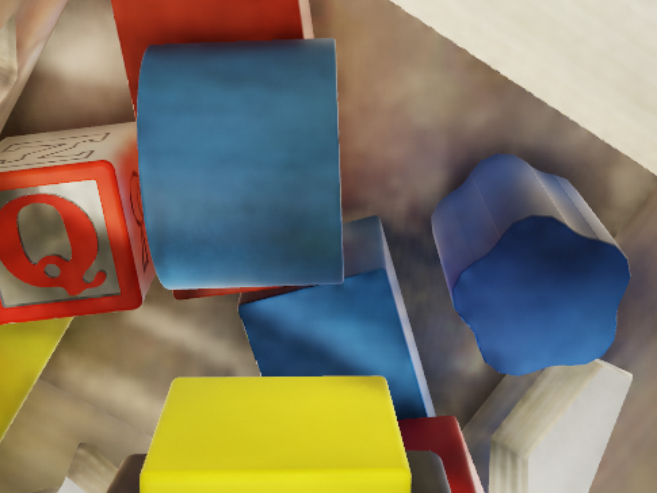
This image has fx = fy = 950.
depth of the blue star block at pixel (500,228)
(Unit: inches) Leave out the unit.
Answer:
6.5
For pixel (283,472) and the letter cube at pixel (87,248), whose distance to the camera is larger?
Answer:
letter cube at pixel (87,248)
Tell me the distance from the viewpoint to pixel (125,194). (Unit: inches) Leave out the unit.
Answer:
6.8
